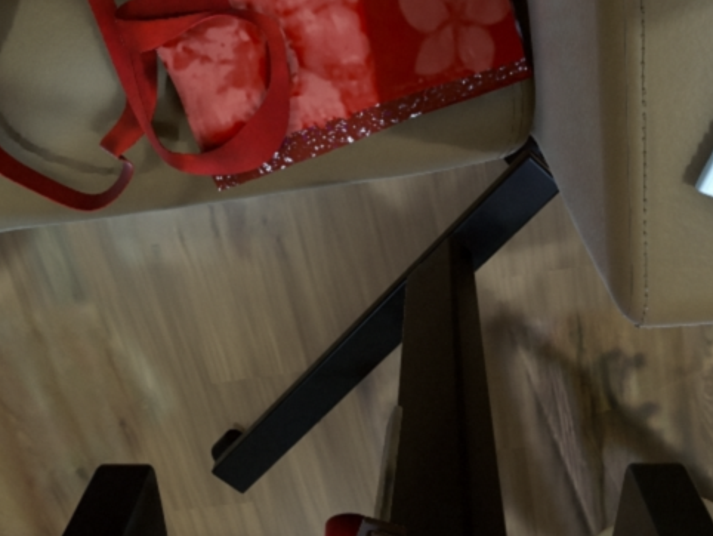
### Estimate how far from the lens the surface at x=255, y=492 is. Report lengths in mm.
1205 mm

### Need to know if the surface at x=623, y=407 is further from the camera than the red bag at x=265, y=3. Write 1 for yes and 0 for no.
1

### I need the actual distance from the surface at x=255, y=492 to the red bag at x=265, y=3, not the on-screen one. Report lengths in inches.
37.6 in

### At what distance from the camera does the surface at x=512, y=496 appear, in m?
1.161 m

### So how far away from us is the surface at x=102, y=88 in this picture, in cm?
46.4 cm

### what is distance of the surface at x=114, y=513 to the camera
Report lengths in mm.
89 mm

